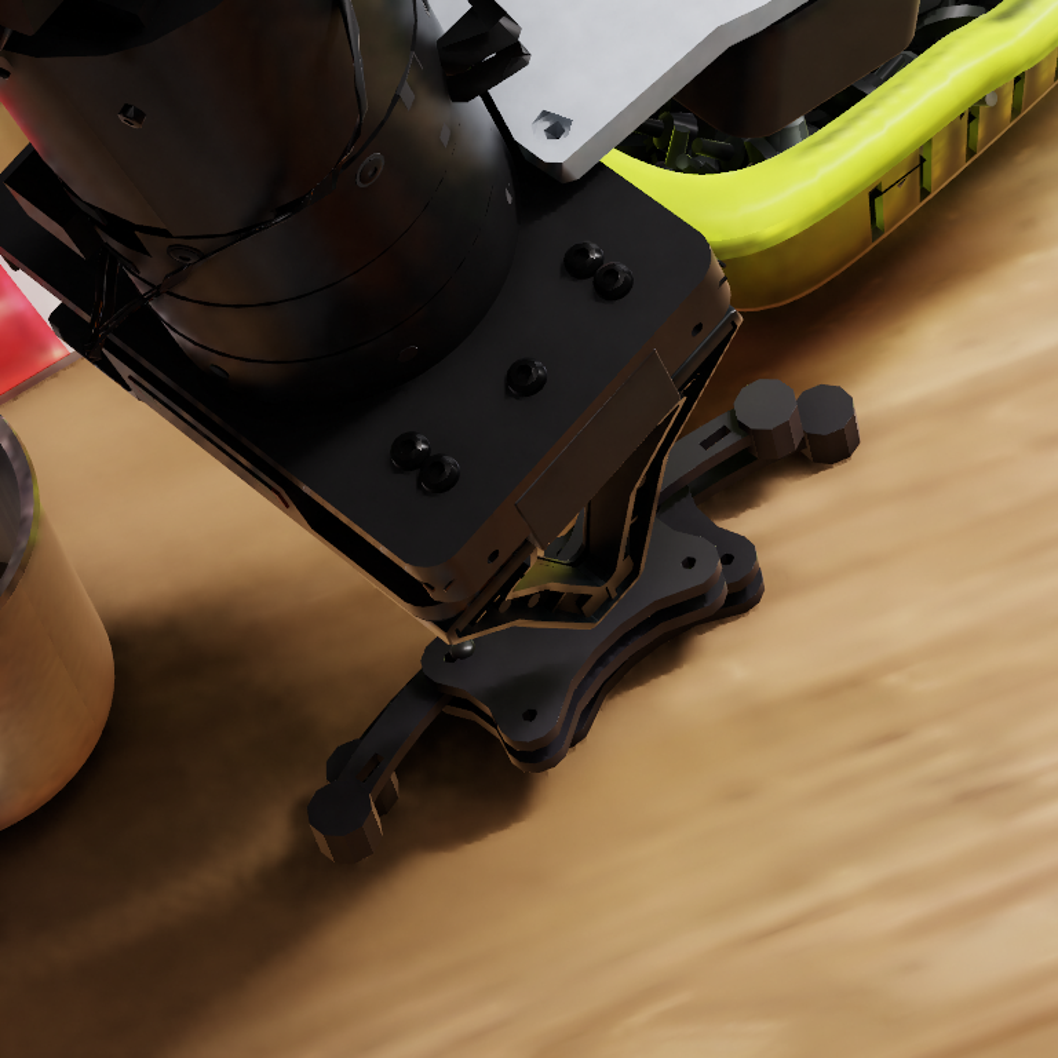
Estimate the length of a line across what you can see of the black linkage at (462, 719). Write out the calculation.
Actual span ≈ 8.0 cm
Edge pixels: (308, 804), (724, 576)
Span in pixels = √((724 - 308)² + (804 - 576)²) = 474 px
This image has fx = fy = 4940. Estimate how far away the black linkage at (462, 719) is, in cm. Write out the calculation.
Depth = focal length · actual span / span in pixels = 4940 · 8.0 / 474 = 83.4 cm
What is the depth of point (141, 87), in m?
0.636
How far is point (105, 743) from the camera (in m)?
0.857
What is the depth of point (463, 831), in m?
0.836
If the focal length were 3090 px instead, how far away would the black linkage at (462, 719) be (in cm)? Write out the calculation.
Depth = focal length · actual span / span in pixels = 3090 · 8.0 / 474 = 52.2 cm
